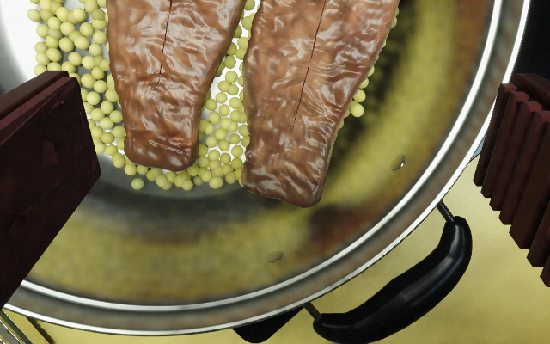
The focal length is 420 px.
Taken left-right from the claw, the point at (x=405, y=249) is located 9.0 cm to the right.
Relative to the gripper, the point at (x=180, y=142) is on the left.
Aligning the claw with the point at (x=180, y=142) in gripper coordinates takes 5.4 cm to the left and 6.3 cm down.
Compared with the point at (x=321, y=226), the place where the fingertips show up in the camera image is higher.
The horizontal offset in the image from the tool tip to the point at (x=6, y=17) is 14.4 cm to the left.
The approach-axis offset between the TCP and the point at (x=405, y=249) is 16.8 cm.
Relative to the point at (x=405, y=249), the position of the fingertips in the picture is higher.
